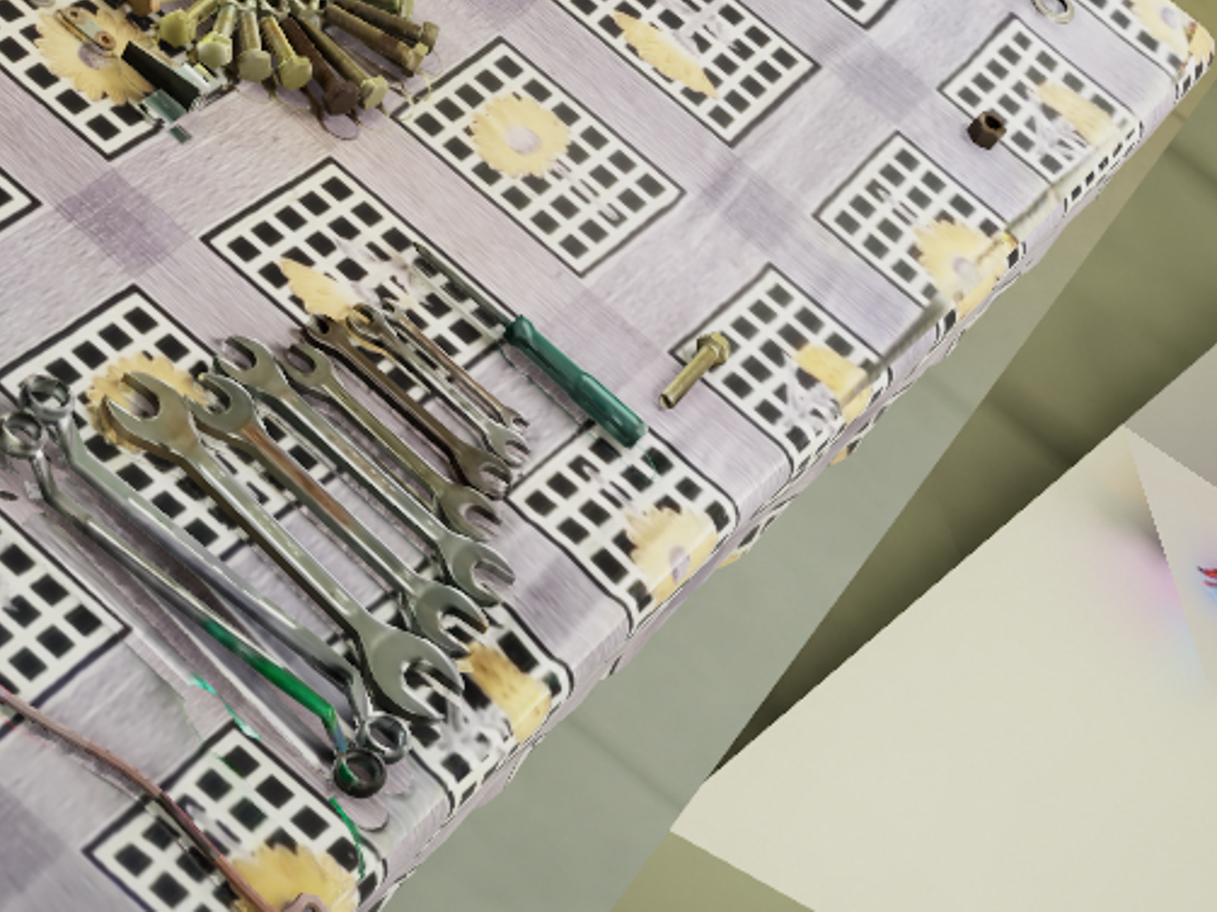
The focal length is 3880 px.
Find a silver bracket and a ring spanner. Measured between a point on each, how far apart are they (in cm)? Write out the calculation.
Silver bracket: at (168, 100), depth ~ 191.5 cm
Ring spanner: at (245, 601), depth ~ 168.2 cm
Gap in the image plane ~ 23.7 cm
Depth gap = 191.5 - 168.2 = 23.3 cm
Straight-line distance = sqrt(gap in the image plane**2 + depth gap**2) = sqrt(23.7**2 + 23.3**2) = 33.2 cm
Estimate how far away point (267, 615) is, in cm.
168.0
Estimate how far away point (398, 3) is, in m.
2.04
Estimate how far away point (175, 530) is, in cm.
169.7
